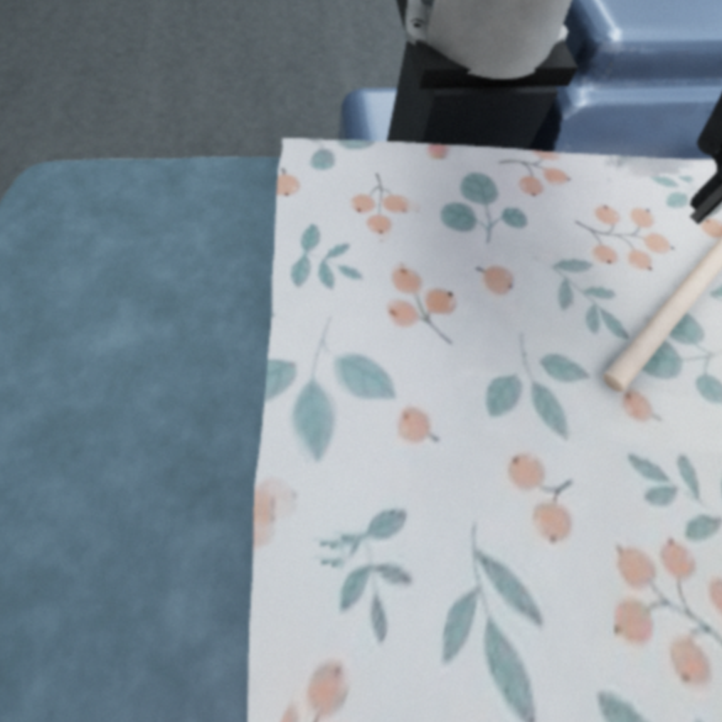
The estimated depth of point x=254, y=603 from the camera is 15 inches.
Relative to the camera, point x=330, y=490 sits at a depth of 16 inches.
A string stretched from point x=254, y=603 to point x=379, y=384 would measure 6 inches.
